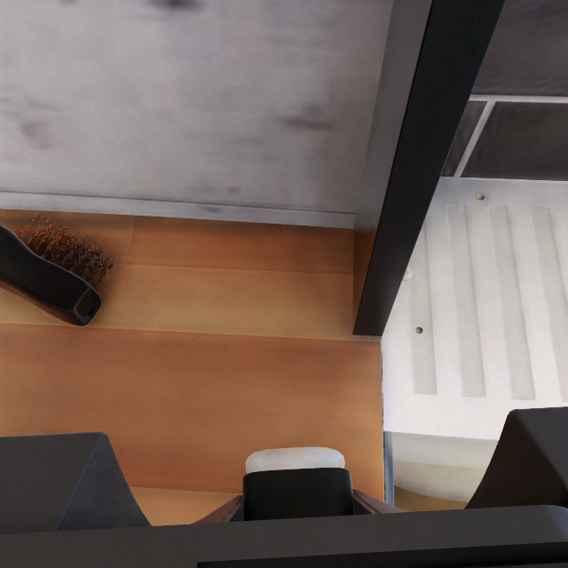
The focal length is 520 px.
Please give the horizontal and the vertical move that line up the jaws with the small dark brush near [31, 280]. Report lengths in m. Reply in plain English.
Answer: Go 0.098 metres to the left and 0.037 metres up.
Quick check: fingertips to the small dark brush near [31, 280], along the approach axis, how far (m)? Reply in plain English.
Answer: Approximately 0.076 metres.
